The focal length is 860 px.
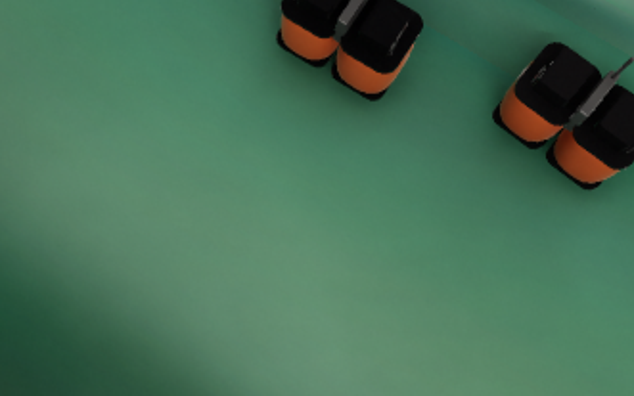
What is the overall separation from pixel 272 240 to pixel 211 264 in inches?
1.07

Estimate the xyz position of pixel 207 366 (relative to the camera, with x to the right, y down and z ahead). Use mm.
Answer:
(-43, 67, 334)

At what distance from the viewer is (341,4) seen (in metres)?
0.348

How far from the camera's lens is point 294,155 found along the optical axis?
1.185 feet

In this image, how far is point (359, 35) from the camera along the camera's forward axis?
0.340 meters

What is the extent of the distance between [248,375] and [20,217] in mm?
114

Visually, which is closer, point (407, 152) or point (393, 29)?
point (393, 29)

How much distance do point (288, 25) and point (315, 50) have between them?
1.6 cm

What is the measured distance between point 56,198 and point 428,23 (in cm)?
17.6

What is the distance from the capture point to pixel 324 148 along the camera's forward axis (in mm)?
363

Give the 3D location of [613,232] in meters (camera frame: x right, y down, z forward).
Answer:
(0.120, 0.015, 0.366)

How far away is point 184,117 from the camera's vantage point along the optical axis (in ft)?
1.183

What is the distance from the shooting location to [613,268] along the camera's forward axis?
1.189ft

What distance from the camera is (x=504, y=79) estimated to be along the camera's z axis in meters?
0.380

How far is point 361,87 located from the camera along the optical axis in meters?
0.362
